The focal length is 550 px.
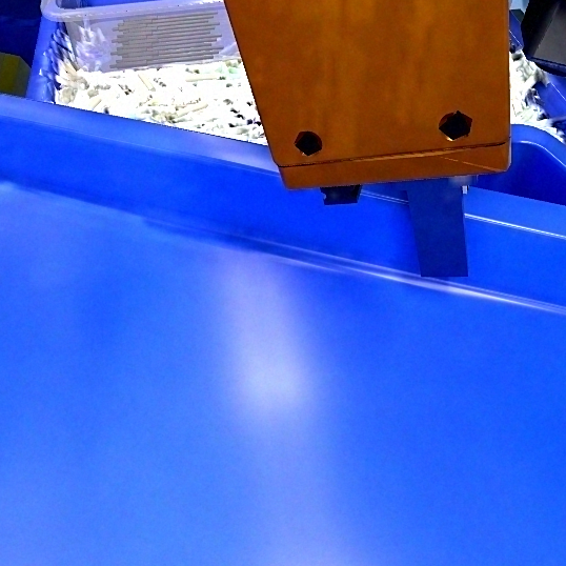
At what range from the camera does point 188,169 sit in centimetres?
21.6

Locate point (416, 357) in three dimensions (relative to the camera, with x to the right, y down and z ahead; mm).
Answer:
(49, 27, 205)

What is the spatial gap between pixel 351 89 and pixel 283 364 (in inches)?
4.95

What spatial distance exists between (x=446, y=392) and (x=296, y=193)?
0.299ft

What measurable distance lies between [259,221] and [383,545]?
126 millimetres

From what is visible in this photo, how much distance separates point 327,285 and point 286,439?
6.5cm

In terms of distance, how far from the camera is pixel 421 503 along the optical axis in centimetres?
17.7

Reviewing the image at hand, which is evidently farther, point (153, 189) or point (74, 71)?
point (74, 71)

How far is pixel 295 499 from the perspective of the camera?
0.177 m

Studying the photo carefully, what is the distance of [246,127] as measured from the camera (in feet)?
1.346

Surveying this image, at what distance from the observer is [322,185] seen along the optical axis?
0.111m

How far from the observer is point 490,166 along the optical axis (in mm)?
99

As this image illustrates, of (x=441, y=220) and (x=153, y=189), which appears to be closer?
(x=441, y=220)

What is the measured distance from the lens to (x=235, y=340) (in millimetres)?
208

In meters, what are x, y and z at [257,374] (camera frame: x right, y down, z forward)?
(-0.010, 0.033, 0.201)

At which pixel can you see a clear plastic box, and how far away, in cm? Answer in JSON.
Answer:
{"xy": [152, 39], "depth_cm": 43.2}

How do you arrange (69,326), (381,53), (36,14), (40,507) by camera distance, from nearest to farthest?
(381,53) → (40,507) → (69,326) → (36,14)

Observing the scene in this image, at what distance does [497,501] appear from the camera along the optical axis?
177 mm
